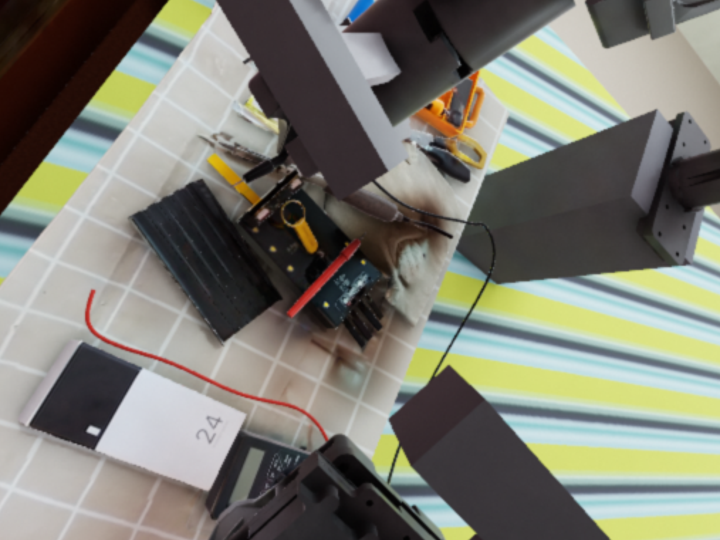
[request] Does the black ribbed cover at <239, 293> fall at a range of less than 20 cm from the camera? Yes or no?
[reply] no
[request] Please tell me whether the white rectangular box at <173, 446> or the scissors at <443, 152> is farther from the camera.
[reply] the scissors
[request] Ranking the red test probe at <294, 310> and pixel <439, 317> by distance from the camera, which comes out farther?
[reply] pixel <439, 317>
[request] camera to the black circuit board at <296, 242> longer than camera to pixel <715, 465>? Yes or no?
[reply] no
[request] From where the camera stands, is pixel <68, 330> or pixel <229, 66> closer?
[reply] pixel <68, 330>
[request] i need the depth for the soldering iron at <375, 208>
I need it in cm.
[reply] 43.3 cm
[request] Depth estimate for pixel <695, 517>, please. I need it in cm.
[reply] 108.8 cm
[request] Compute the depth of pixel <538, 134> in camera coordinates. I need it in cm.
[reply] 94.7 cm
